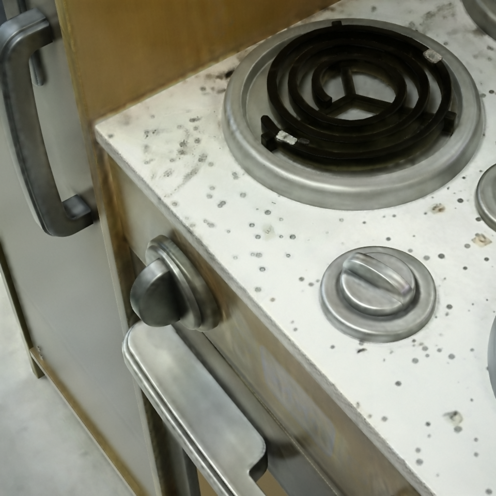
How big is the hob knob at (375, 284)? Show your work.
True span ≈ 3.4 cm
Edges: (340, 284), (415, 284)
Span in the image = 415 - 340 = 75 px
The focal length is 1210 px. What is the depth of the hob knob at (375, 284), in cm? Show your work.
Depth = focal length · true span / span in the image = 1210 · 3.4 / 75 = 54.9 cm
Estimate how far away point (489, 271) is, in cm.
56.7
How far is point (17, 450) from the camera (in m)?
1.172
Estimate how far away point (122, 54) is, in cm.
62.2
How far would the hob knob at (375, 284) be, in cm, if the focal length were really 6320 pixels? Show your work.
Depth = focal length · true span / span in the image = 6320 · 3.4 / 75 = 286.5 cm
